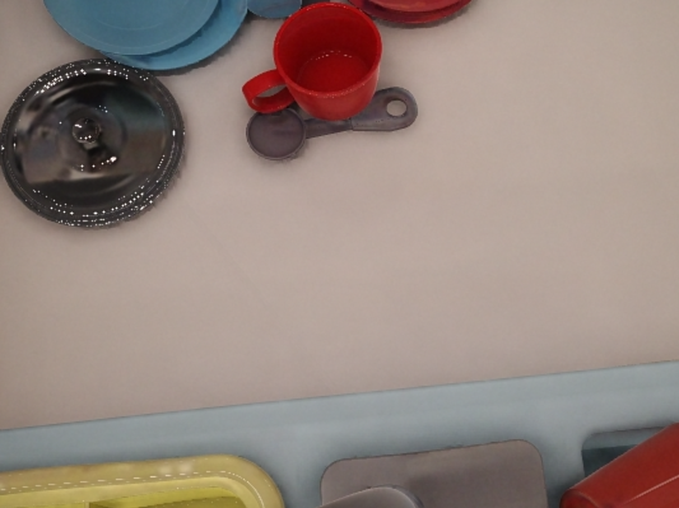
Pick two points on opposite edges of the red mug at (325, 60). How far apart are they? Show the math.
Real span: about 5.5 cm
Opposite edges: (272, 54), (379, 67)
Span in the image = sqrt((379 - 272)^2 + (67 - 54)^2) = 108 px
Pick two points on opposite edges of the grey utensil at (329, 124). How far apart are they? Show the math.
Real span: about 9.4 cm
Opposite edges: (247, 140), (417, 108)
Span in the image = sqrt((417 - 247)^2 + (140 - 108)^2) = 173 px
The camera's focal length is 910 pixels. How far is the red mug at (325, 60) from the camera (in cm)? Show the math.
Distance from the camera = focal length * real span / span in the image = 910 * 5.5 / 108 = 46.3 cm
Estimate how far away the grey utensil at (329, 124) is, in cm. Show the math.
Distance from the camera = focal length * real span / span in the image = 910 * 9.4 / 173 = 49.4 cm
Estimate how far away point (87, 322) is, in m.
0.46
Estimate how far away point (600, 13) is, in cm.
52.8
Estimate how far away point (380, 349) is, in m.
0.47
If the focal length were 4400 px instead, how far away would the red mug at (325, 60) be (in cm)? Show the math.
Distance from the camera = focal length * real span / span in the image = 4400 * 5.5 / 108 = 224.1 cm
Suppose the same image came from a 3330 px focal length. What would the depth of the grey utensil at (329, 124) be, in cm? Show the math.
Distance from the camera = focal length * real span / span in the image = 3330 * 9.4 / 173 = 180.9 cm
